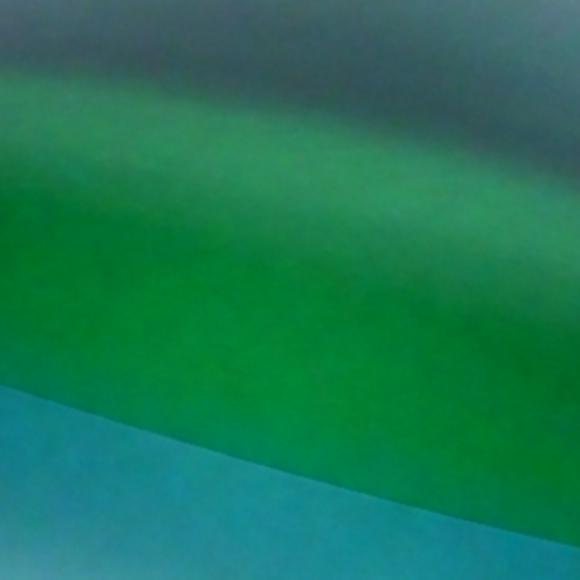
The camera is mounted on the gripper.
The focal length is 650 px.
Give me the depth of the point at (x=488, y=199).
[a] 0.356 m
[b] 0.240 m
b
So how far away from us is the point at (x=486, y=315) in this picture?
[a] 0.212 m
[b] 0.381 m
a
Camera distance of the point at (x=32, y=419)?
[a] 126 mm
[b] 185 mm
b
